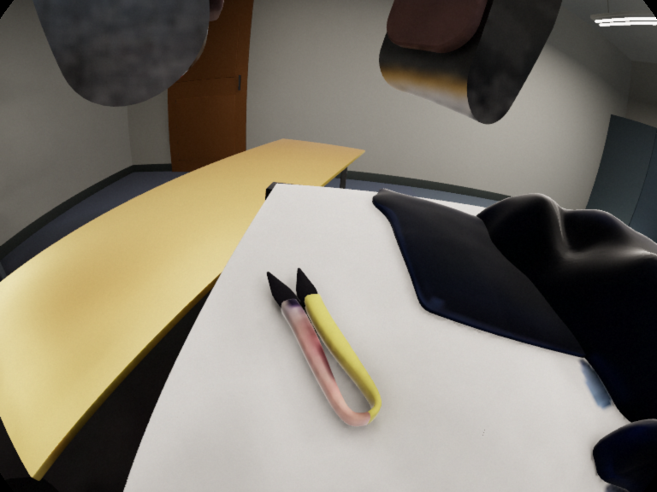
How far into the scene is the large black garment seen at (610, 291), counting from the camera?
11.8 centimetres.
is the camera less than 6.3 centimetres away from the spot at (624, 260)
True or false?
False.
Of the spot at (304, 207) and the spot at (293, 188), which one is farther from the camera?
The spot at (293, 188).
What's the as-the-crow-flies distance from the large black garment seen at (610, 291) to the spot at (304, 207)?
28.6 centimetres.
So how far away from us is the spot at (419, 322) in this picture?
15.1 centimetres.
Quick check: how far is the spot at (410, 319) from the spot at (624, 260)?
18.6 centimetres.
